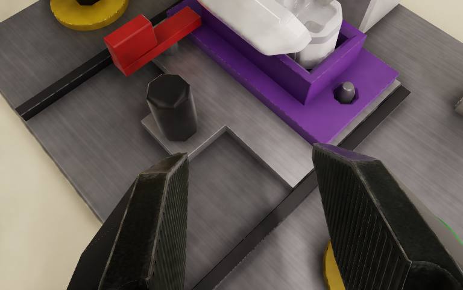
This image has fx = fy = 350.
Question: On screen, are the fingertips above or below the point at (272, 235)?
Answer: The fingertips appear above the point at (272, 235) in the photo.

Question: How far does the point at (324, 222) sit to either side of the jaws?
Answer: 3.4 cm to the right to line up with the point at (324, 222).

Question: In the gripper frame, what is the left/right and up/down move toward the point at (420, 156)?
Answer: Aligning the claw with the point at (420, 156) in the end effector's frame takes 8.0 cm to the right and 2.6 cm down.

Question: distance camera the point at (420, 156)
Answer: Roughly 15.2 cm.

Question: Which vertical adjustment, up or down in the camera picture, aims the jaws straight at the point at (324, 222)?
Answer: Go down.

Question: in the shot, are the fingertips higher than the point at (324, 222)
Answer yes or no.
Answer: Yes.

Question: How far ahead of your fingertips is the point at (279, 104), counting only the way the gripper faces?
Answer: Something like 5.2 cm.

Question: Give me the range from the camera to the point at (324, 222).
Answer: It's about 14.1 cm away.

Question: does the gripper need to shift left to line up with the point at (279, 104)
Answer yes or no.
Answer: No

